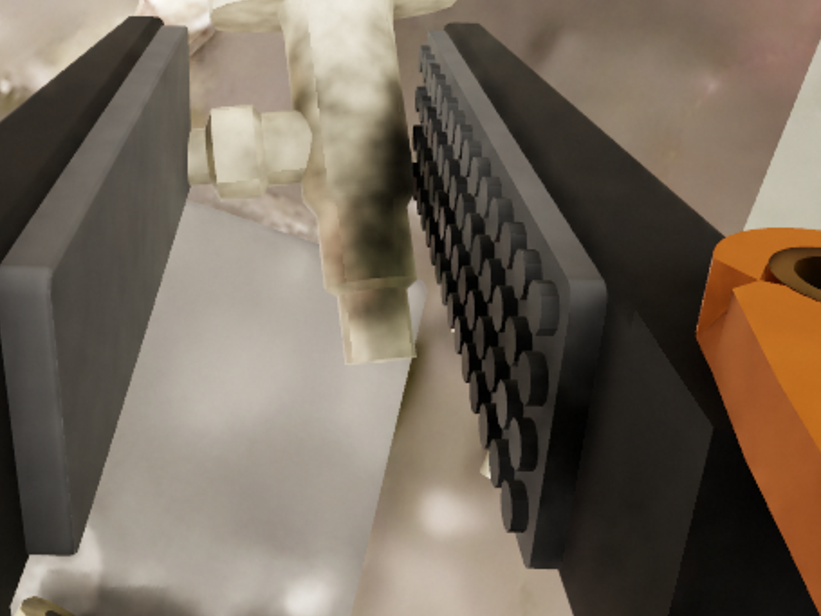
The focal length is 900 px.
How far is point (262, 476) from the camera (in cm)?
15.1
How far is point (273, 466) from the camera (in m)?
0.151
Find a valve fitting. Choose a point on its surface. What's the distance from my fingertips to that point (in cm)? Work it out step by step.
Where the fingertips would meet: pixel (301, 112), depth ~ 10.9 cm
Valve fitting: pixel (359, 176), depth ~ 10.4 cm
Forward = object depth - fingertip depth = 10.4 - 10.9 = -0.5 cm
Right of the fingertips ~ 0.7 cm
Down from the fingertips ~ 0.8 cm
Straight-line distance = sqrt(forward**2 + right**2 + down**2) = sqrt((-0.5)**2 + 0.7**2 + 0.8**2) = 1.2 cm
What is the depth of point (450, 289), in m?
0.082
